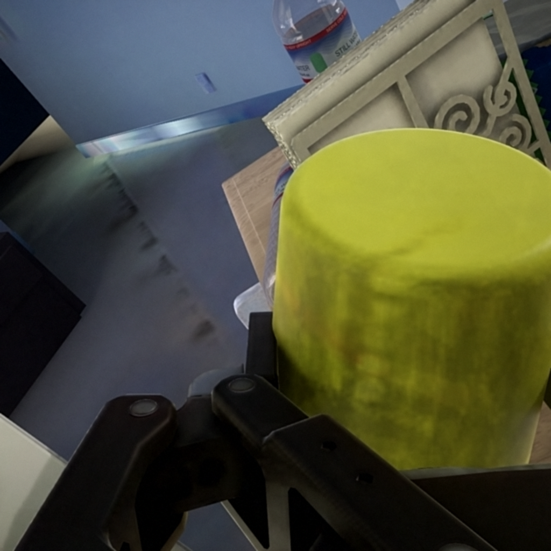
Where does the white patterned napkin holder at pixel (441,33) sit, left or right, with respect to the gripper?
right
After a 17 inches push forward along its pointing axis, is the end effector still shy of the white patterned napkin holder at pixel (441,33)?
no
